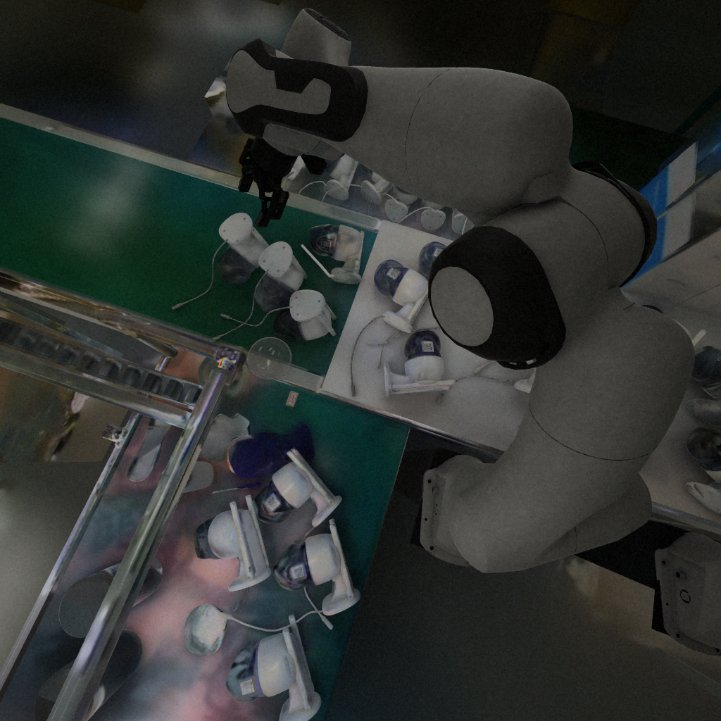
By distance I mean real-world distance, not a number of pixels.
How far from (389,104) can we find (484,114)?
10.0 centimetres

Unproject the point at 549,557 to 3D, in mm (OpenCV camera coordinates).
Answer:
(221, 230, 412)

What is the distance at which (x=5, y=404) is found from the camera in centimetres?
103.8

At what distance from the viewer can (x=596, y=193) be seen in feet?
0.929

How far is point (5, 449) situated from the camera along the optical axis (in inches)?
42.63

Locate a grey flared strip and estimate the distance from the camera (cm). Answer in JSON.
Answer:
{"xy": [155, 431], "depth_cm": 81.2}

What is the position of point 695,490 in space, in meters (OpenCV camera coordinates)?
(0.739, 0.287, 0.779)

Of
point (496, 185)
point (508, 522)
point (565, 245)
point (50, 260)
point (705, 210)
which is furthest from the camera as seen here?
point (50, 260)

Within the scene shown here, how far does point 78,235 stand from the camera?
37.23 inches

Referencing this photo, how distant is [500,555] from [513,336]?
0.287 metres

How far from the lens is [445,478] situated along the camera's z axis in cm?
70.7

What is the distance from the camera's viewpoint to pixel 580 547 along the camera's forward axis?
41.7 centimetres

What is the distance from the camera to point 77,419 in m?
1.316

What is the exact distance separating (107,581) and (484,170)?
2.619 feet

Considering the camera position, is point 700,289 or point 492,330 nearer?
point 492,330

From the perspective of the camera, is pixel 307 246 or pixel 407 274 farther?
pixel 307 246

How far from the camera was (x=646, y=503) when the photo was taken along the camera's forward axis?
1.394 ft

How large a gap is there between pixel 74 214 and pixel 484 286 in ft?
3.859
